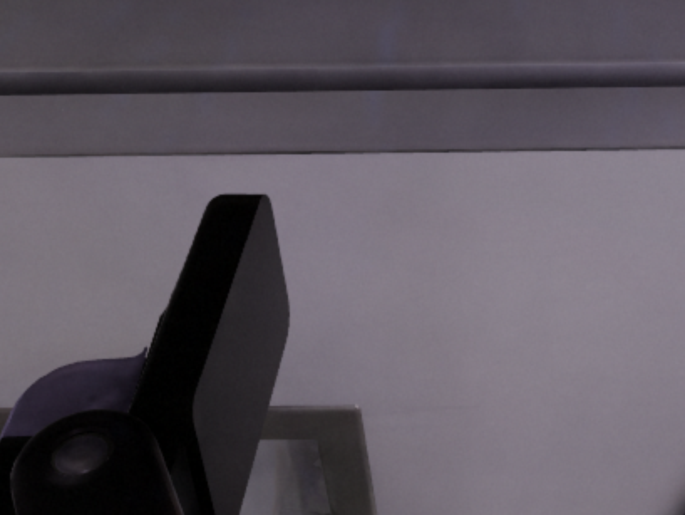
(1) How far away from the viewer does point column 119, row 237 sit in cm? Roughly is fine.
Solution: 41 cm
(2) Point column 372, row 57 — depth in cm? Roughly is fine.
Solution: 42 cm
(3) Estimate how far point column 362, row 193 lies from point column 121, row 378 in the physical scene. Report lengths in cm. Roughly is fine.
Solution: 27 cm
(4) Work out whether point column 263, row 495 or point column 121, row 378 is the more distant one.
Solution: point column 263, row 495
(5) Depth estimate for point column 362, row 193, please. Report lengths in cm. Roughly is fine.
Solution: 38 cm
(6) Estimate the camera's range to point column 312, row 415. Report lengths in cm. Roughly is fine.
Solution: 45 cm
